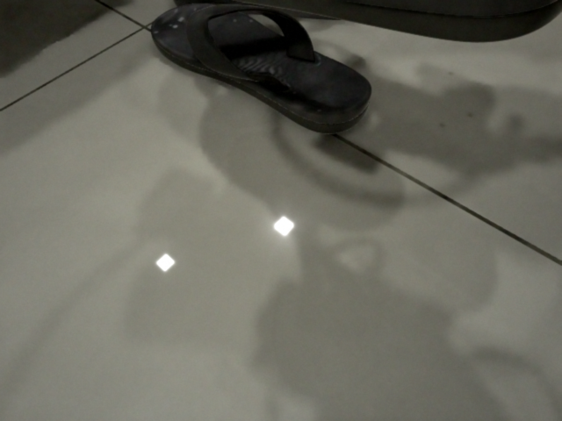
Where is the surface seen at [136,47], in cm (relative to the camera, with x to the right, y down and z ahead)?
(-16.9, -19.1, 39.0)

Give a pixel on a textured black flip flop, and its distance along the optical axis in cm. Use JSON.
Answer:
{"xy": [298, 90], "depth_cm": 31.8}

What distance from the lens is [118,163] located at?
301mm

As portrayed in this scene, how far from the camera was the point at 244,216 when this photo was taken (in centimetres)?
26.9

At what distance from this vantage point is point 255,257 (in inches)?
9.85

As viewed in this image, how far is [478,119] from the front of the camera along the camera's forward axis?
1.031 ft

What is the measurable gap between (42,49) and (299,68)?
310mm

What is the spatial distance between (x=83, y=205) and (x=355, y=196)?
0.743ft

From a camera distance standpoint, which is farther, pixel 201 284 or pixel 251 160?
pixel 251 160

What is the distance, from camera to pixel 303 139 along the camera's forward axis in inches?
12.17

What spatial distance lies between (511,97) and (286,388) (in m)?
0.34

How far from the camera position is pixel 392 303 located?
0.752ft

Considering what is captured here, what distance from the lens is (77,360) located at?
0.22 meters

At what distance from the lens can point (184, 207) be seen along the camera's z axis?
275 mm

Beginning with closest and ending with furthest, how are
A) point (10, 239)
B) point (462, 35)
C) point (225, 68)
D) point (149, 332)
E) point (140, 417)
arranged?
point (462, 35) → point (140, 417) → point (149, 332) → point (10, 239) → point (225, 68)

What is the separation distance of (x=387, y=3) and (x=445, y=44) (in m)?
0.27

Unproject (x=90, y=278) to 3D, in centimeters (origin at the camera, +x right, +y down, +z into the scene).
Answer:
(-14.0, 5.0, 24.6)

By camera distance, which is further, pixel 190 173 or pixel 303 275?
pixel 190 173
